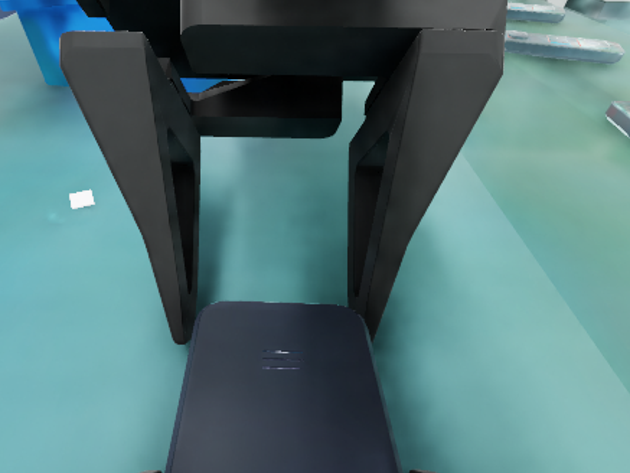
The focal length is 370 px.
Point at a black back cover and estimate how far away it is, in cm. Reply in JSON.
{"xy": [283, 426], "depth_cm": 7.9}
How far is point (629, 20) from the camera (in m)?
0.54
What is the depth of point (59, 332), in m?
0.13
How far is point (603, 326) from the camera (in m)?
0.14
